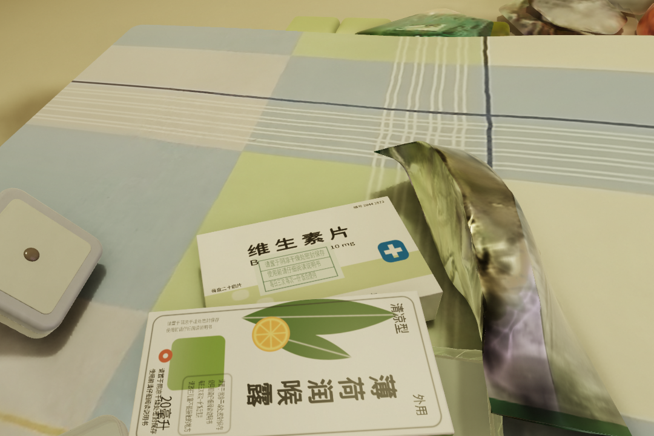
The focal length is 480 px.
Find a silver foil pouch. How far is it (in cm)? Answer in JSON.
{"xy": [525, 344], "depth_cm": 17.6}
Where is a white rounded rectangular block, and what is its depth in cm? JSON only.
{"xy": [8, 241], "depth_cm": 24.2}
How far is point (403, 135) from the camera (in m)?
0.354
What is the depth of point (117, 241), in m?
0.302
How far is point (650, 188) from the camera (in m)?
0.288
